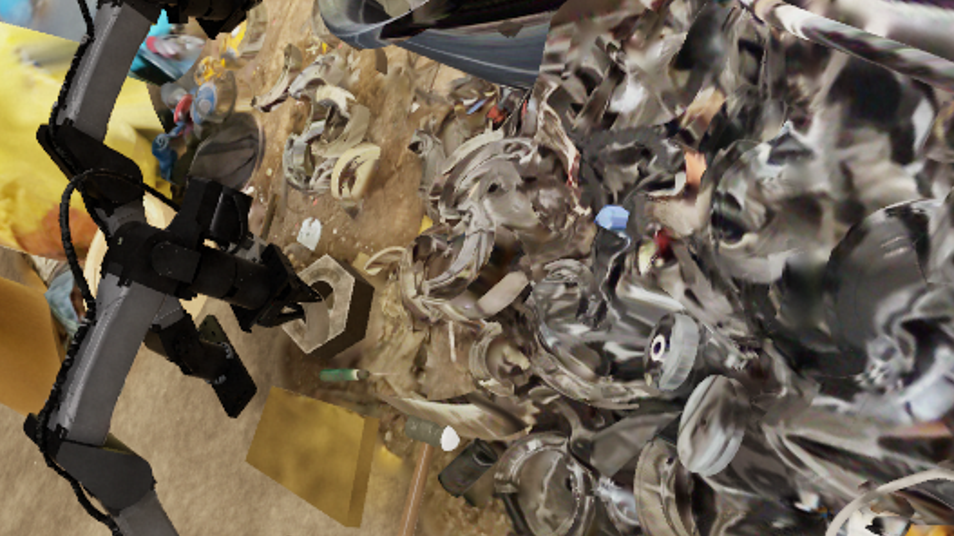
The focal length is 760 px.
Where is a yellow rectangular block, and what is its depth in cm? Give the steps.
Position in the image: (288, 439)
Edges: (301, 497), (331, 403)
Size in the image = √((331 - 301)² + (497 - 403)²) = 99 px
Actual size ≈ 13.8 cm
Depth = focal length · actual size / size in the image = 760 · 13.8 / 99 = 105.9 cm
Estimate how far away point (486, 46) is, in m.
0.788
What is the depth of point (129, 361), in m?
0.821
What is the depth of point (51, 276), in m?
1.578
